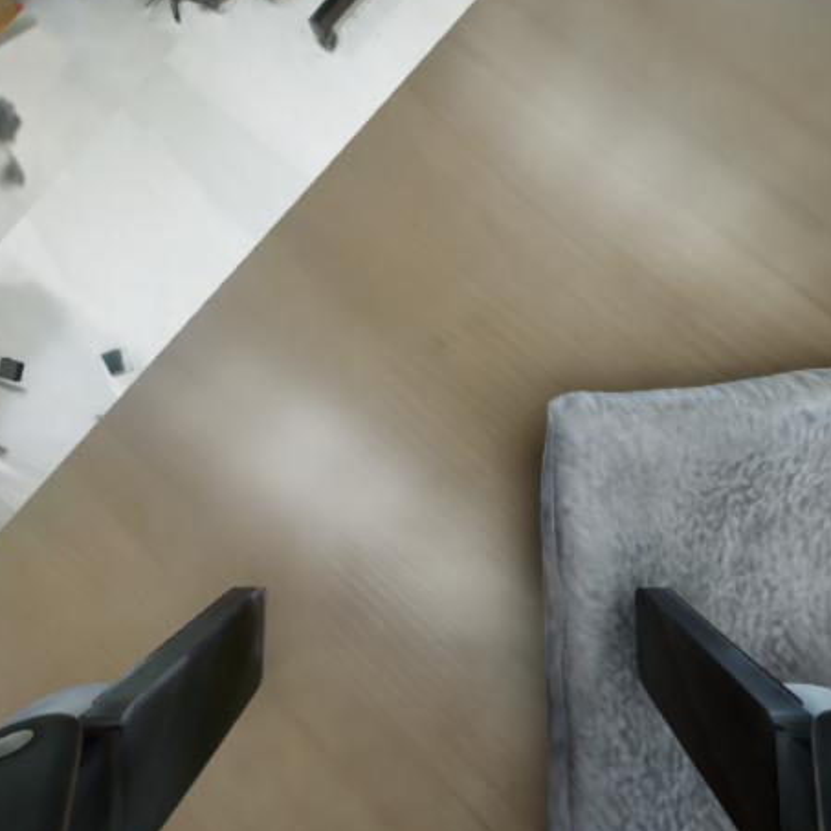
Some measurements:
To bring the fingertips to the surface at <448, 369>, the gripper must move 0 cm to the left, 7 cm up and 1 cm forward.
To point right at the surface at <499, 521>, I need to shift 1 cm to the right and 2 cm up.
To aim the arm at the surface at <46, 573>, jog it 13 cm to the left and 0 cm up.
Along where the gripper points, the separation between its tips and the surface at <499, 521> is 1 cm.
